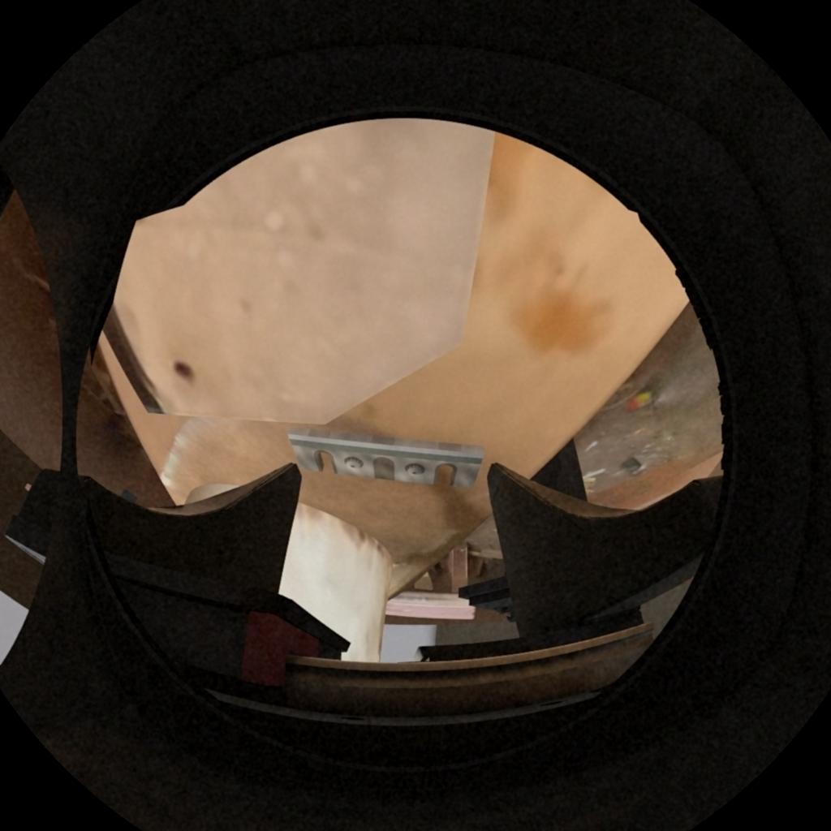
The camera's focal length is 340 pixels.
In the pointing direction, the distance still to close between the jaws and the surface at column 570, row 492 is 8 centimetres.
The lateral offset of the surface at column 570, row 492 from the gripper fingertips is 18 centimetres right.
